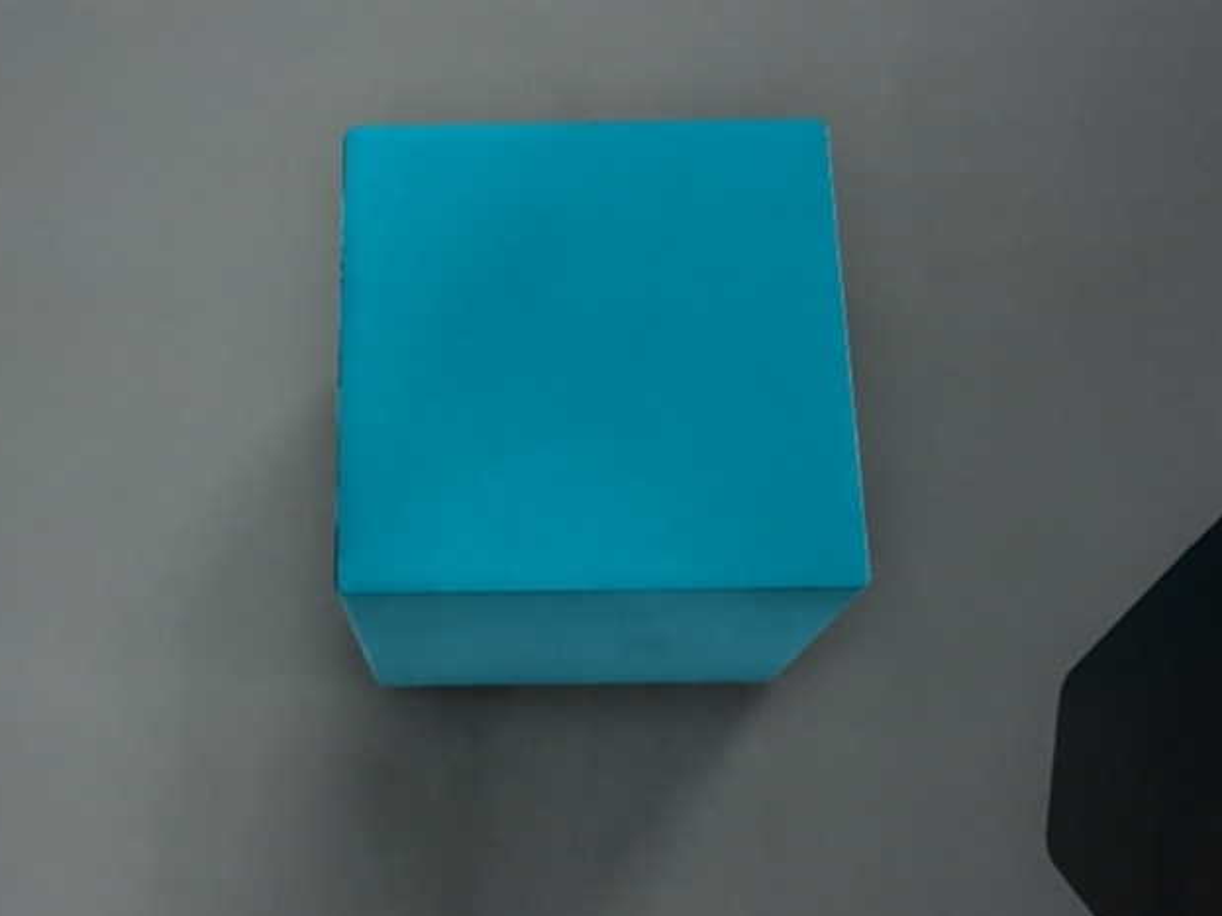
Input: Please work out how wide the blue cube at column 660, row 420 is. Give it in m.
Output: 0.039m
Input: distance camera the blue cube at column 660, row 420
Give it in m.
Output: 0.113m
